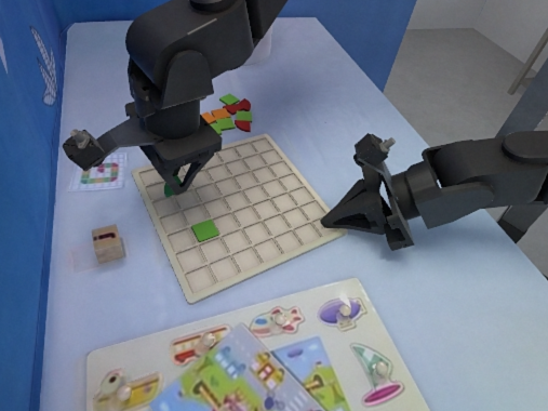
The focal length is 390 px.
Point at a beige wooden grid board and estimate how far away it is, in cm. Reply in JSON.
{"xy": [263, 231], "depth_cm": 49.1}
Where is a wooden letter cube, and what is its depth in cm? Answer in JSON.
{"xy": [106, 243], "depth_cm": 42.1}
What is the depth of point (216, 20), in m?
0.332
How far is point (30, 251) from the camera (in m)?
0.352
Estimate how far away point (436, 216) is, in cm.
43.7
